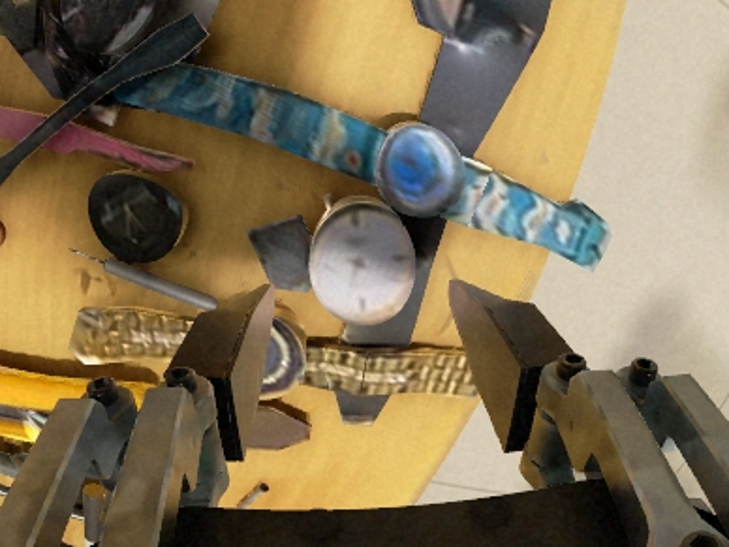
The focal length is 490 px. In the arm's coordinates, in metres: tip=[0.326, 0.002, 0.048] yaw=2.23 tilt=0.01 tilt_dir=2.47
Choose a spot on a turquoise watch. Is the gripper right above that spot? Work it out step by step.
Turquoise watch: pixel (205, 96)
Where the gripper would land: (359, 274)
Gap right in the picture: about -0.046 m
Gap up in the picture: about 0.057 m
Picture right, in the arm's axes = (cos(yaw), sin(yaw)) = (cos(2.23), sin(2.23)) = (-0.612, 0.790)
Picture up, in the arm's axes = (-sin(yaw), cos(yaw)) = (-0.790, -0.612)
Move = gap right * picture right + gap up * picture up = -0.046 * (-0.612, 0.790) + 0.057 * (-0.790, -0.612) = (-0.017, -0.071) m
Target = tip + move = (0.326, 0.002) + (-0.017, -0.071) = (0.309, -0.069) m
Length of the move = sqrt((-0.017)^2 + (-0.071)^2) = 0.073 m
Lined up (within 0.02 m)? 0.073 >= 0.02, so no
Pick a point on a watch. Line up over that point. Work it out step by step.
Watch: pixel (374, 267)
Where the gripper would land: (359, 274)
Gap right in the picture: about 0.005 m
Gap up in the picture: about 0.001 m
Picture right, in the arm's axes = (cos(yaw), sin(yaw)) = (cos(2.23), sin(2.23)) = (-0.612, 0.790)
Picture up, in the arm's axes = (-sin(yaw), cos(yaw)) = (-0.790, -0.612)
Move = gap right * picture right + gap up * picture up = 0.005 * (-0.612, 0.790) + 0.001 * (-0.790, -0.612) = (-0.004, 0.003) m
Target = tip + move = (0.326, 0.002) + (-0.004, 0.003) = (0.322, 0.005) m
Length of the move = sqrt((-0.004)^2 + 0.003^2) = 0.005 m
Lined up already (within 0.02 m)? 0.005 < 0.02, so yes
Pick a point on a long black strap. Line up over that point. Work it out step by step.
Long black strap: pixel (485, 62)
Where the gripper would land: (359, 274)
Gap right in the picture: about 0.043 m
Gap up in the picture: about 0.065 m
Picture right, in the arm's axes = (cos(yaw), sin(yaw)) = (cos(2.23), sin(2.23)) = (-0.612, 0.790)
Picture up, in the arm's axes = (-sin(yaw), cos(yaw)) = (-0.790, -0.612)
Move = gap right * picture right + gap up * picture up = 0.043 * (-0.612, 0.790) + 0.065 * (-0.790, -0.612) = (-0.078, -0.006) m
Target = tip + move = (0.326, 0.002) + (-0.078, -0.006) = (0.248, -0.004) m
Length of the move = sqrt((-0.078)^2 + (-0.006)^2) = 0.078 m
Lined up already (within 0.02 m)? 0.078 >= 0.02, so no
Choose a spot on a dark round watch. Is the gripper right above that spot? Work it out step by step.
Dark round watch: pixel (139, 234)
Where the gripper would land: (359, 274)
Gap right in the picture: about -0.073 m
Gap up in the picture: about 0.014 m
Picture right, in the arm's axes = (cos(yaw), sin(yaw)) = (cos(2.23), sin(2.23)) = (-0.612, 0.790)
Picture up, in the arm's axes = (-sin(yaw), cos(yaw)) = (-0.790, -0.612)
Move = gap right * picture right + gap up * picture up = -0.073 * (-0.612, 0.790) + 0.014 * (-0.790, -0.612) = (0.034, -0.066) m
Target = tip + move = (0.326, 0.002) + (0.034, -0.066) = (0.360, -0.064) m
Length of the move = sqrt(0.034^2 + (-0.066)^2) = 0.074 m
Lined up (within 0.02 m)? 0.074 >= 0.02, so no
